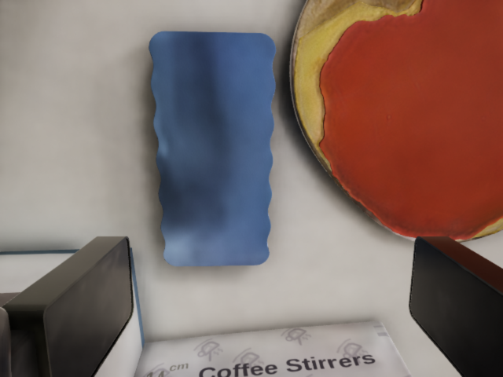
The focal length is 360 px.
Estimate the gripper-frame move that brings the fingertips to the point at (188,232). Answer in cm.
Left: 3.5 cm, down: 1.4 cm, forward: 6.8 cm
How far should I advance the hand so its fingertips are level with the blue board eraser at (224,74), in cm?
~6.1 cm
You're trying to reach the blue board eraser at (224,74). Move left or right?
Left
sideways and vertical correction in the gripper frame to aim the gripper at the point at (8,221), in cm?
Left: 13.1 cm, down: 1.3 cm
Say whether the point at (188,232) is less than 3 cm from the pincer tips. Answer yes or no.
No
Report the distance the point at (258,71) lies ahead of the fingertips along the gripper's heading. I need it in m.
~0.061 m
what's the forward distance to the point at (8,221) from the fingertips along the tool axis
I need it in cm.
~8.5 cm
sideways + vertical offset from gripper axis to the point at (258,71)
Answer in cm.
Left: 0.2 cm, up: 5.8 cm
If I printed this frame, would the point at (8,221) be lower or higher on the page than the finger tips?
Higher
